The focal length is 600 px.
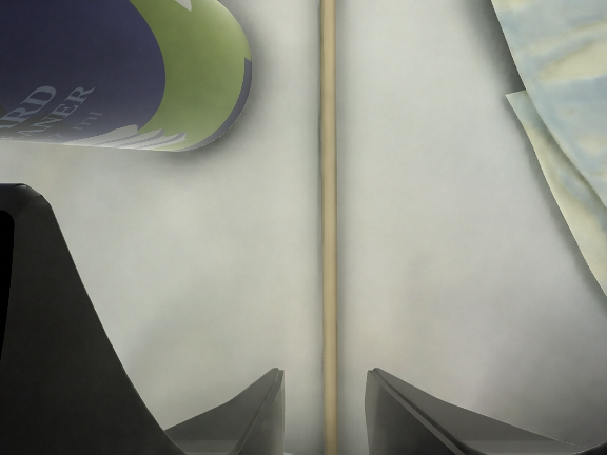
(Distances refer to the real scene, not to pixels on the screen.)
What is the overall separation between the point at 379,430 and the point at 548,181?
104 millimetres

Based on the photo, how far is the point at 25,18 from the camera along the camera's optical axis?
8.0 centimetres

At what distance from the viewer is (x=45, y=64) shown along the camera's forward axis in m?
0.089

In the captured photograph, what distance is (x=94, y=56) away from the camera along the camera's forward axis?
99 mm

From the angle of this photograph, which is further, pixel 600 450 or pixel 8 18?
pixel 8 18

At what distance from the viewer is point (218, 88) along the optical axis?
161 mm

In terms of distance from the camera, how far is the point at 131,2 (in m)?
0.105

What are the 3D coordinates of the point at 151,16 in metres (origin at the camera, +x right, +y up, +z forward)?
(-0.029, 0.040, 0.114)

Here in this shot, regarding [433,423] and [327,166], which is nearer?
[433,423]

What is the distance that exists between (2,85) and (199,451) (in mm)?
59

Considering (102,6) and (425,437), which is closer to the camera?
(425,437)

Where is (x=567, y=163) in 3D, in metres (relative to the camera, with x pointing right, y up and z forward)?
(0.077, 0.019, 0.177)

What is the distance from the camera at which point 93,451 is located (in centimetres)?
2.2

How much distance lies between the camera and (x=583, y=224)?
178 millimetres

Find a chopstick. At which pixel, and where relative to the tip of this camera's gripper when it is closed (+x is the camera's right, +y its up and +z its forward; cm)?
[328,31], offset (0.3, 9.3, 5.5)

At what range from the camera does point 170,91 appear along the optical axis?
0.438 ft

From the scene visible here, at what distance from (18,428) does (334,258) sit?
175mm
